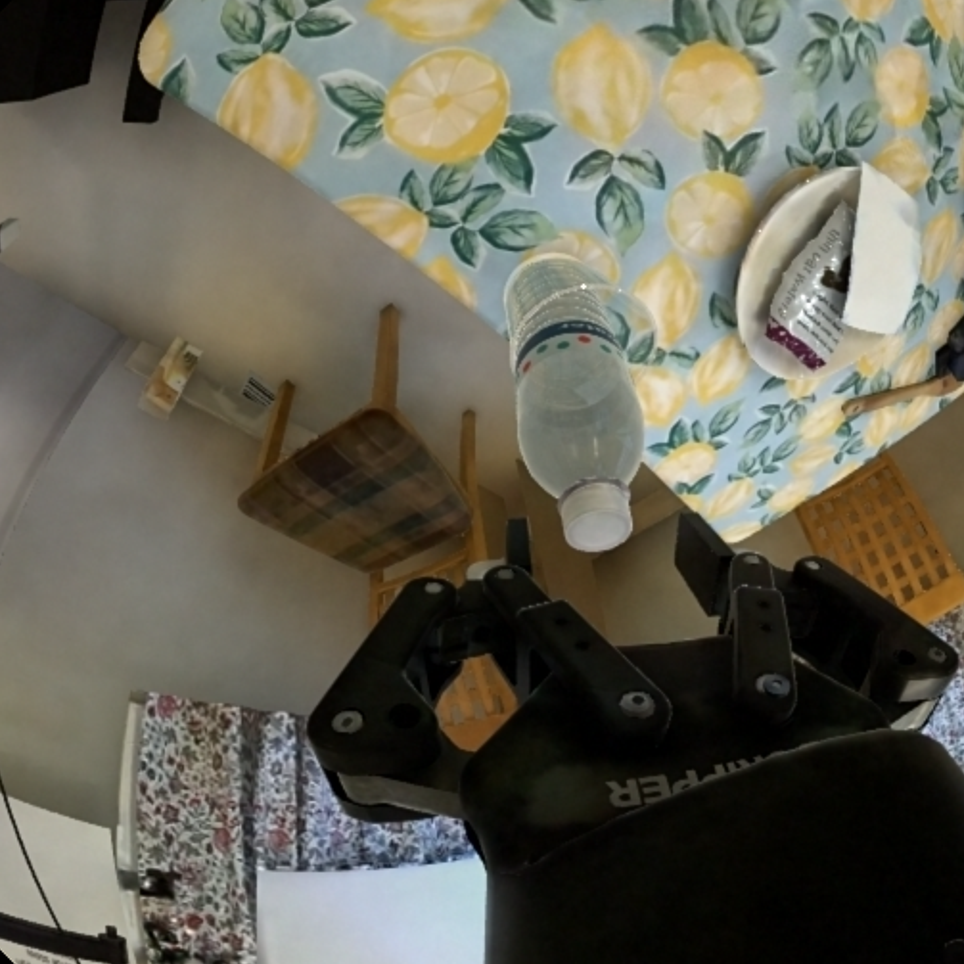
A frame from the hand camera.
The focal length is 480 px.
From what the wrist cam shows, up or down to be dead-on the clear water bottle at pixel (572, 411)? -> up
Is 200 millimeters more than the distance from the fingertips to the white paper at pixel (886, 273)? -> no
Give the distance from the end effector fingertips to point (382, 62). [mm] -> around 292 millimeters
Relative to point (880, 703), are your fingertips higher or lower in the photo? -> higher
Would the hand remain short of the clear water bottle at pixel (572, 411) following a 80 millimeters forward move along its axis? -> no
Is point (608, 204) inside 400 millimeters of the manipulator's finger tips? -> yes
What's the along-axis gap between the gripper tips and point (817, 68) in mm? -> around 128 millimeters
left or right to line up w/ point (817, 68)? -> right
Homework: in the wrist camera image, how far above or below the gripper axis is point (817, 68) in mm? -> up by 294 millimeters
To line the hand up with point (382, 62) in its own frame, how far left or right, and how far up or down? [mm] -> left by 109 millimeters and up by 246 millimeters
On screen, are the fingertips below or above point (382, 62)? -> below
